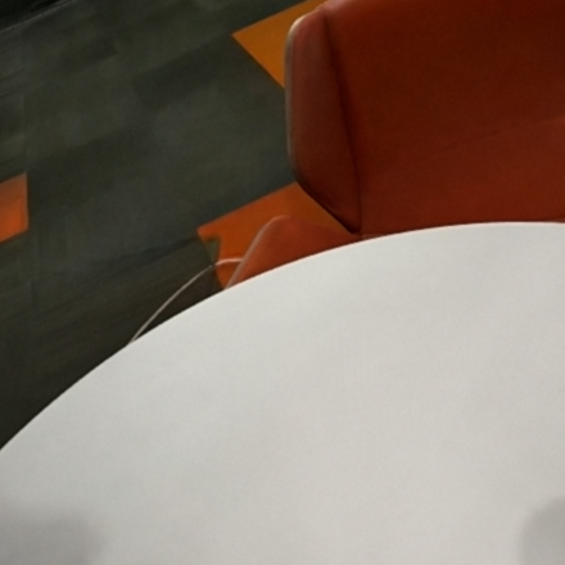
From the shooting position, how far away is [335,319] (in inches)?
28.05

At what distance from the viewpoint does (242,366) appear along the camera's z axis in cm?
70.9

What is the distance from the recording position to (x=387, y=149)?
1260 millimetres

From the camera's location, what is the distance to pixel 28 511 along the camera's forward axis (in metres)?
0.66

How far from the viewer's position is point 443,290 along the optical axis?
2.250 ft

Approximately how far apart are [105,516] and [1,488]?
0.14 metres

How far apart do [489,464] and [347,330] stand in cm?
21.8

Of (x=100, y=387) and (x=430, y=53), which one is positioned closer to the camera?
(x=100, y=387)

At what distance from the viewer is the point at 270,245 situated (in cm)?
115.0

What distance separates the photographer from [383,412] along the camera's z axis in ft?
1.95

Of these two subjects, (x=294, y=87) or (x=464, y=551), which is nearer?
(x=464, y=551)

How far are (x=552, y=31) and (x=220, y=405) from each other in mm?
800

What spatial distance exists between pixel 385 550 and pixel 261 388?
22.2cm

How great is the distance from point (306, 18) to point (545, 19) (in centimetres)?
38.6

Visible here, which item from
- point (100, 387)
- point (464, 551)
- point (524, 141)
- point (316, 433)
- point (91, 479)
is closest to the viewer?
point (464, 551)

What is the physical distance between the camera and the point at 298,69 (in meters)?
1.21

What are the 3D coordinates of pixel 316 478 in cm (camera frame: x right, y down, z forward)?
(2.8, 15.9, 56.8)

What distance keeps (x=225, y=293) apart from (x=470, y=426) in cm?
35.8

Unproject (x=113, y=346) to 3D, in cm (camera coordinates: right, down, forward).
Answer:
(-49.6, 19.1, 215.2)

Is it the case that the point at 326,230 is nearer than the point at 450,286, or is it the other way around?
the point at 450,286

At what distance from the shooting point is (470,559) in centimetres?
46.6

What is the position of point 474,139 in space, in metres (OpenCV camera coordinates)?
(0.324, -0.241, 1.186)

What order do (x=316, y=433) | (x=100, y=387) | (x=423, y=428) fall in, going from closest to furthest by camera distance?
(x=423, y=428) → (x=316, y=433) → (x=100, y=387)
